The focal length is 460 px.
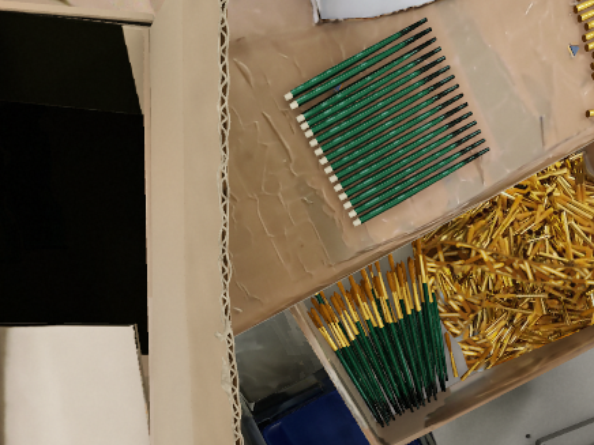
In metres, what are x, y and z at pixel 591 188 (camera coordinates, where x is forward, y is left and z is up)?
(0.561, -0.370, 0.042)

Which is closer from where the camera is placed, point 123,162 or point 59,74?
point 59,74

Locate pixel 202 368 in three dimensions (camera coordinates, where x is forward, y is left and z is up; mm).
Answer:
(197, 40, -63)

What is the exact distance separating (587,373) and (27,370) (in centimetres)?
95.4

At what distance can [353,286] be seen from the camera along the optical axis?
23.34 inches

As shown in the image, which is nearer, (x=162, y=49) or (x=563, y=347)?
(x=162, y=49)

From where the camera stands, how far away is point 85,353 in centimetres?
27.2

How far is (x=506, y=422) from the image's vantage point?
0.86m

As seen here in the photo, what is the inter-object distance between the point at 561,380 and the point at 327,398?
509mm

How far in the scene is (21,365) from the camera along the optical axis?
0.890ft

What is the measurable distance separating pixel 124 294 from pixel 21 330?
0.446ft

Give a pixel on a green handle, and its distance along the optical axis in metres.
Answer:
(356,59), 0.393 metres

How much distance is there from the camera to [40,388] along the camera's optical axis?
10.64 inches

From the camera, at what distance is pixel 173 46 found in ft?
0.70

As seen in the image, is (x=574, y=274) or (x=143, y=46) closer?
(x=143, y=46)

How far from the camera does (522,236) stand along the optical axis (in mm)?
552

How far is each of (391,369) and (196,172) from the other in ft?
1.66

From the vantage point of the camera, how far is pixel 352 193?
0.40 m
